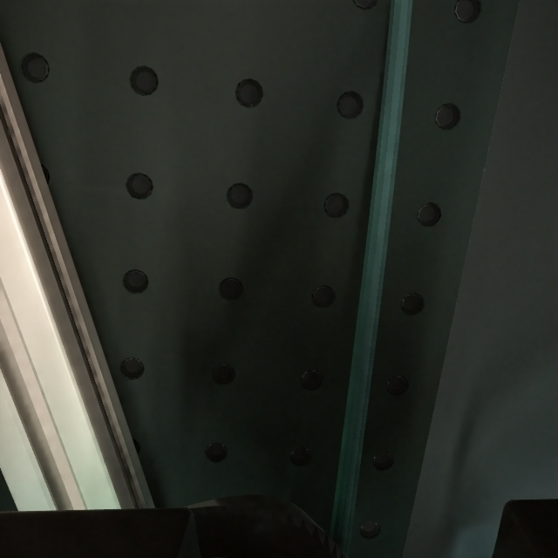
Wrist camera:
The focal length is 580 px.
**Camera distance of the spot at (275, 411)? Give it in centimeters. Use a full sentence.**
The depth of the spot at (275, 411) is 16.7 centimeters.

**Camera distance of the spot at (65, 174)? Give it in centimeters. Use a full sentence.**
The depth of the spot at (65, 174) is 14.3 centimeters.

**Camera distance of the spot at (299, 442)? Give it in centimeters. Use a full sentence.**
The depth of the spot at (299, 442) is 17.1 centimeters.

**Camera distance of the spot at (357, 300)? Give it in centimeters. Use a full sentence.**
The depth of the spot at (357, 300) is 15.9 centimeters.

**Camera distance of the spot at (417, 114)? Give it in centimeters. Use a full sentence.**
The depth of the spot at (417, 114) is 14.6 centimeters.

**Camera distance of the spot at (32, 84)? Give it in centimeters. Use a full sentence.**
The depth of the spot at (32, 84) is 13.7 centimeters.

